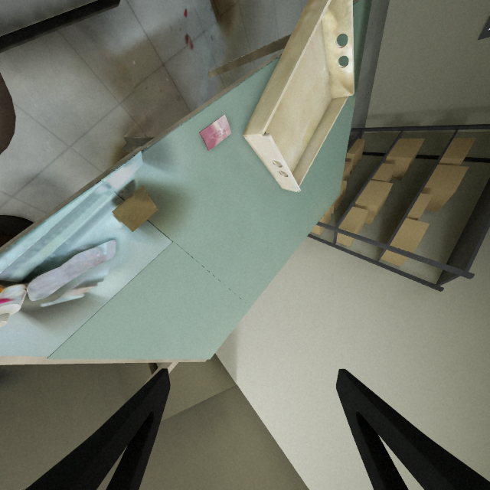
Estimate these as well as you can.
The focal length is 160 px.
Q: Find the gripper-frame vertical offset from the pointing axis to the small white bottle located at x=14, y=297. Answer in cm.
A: It's 1.8 centimetres down in the gripper's frame.
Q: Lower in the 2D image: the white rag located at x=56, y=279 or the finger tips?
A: The finger tips are lower in the 2D image.
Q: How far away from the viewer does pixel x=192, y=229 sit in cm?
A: Close to 35.1 centimetres.
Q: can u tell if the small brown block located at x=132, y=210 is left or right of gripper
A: That's left.
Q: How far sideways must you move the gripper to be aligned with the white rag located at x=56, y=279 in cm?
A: Roughly 26.7 centimetres left.
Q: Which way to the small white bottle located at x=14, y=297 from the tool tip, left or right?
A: I'm going with left.
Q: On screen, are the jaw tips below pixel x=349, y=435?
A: No.
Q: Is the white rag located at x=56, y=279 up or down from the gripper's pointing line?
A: The gripper should go down.
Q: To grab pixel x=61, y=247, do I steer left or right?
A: Going by the photo, left.
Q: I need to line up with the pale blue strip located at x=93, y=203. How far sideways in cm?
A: 22.0 centimetres left, roughly.
